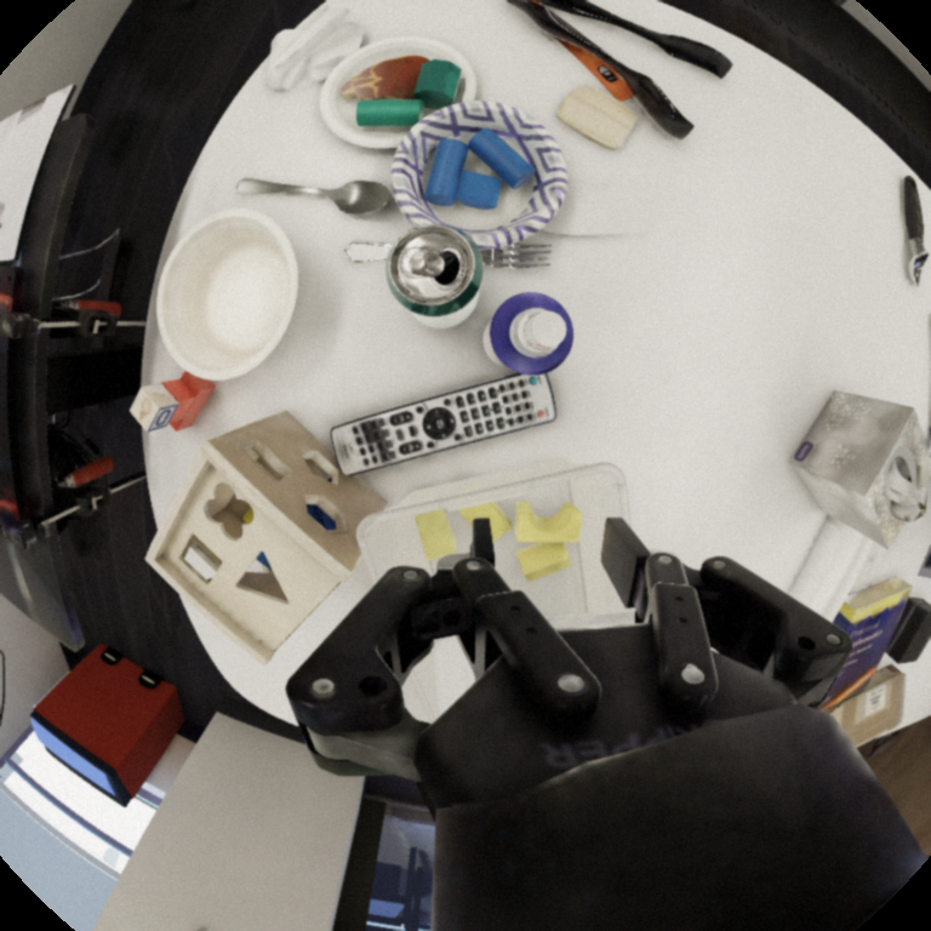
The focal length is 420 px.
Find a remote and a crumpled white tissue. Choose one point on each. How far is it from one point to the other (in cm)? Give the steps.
Remote: pixel (375, 444), depth ~ 37.5 cm
Crumpled white tissue: pixel (298, 60), depth ~ 26.3 cm
Gap across the image ~ 41.3 cm
Depth gap = 37.5 - 26.3 = 11.2 cm
Distance = sqrt(gap across the image**2 + depth gap**2) = sqrt(41.3**2 + 11.2**2) = 42.8 cm
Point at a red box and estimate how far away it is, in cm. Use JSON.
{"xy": [107, 772], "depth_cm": 88.4}
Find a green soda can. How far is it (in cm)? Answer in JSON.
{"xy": [433, 255], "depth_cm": 23.9}
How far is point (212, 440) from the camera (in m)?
0.26
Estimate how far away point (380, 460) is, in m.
0.38
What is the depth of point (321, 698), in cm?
6.9
